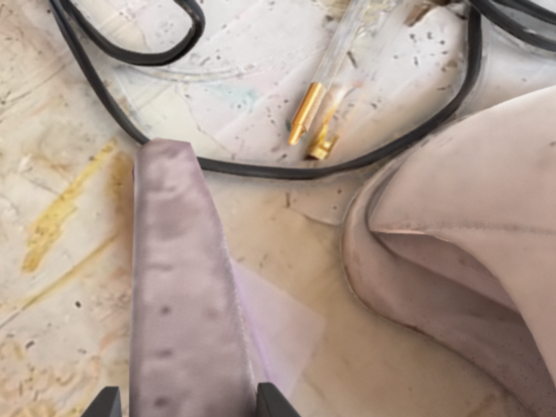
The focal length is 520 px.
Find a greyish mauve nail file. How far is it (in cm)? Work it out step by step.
Position in the image: (192, 286)
Opposite edges: (131, 286), (236, 286)
Size in the image = 236 - 131 = 105 px
True size ~ 2.3 cm
Distance = focal length * true size / size in the image = 520 * 2.3 / 105 = 11.4 cm
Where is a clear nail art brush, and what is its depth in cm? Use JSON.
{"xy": [338, 48], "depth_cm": 21.7}
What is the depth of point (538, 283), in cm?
13.0
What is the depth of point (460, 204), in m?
0.155
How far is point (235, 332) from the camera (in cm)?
11.4
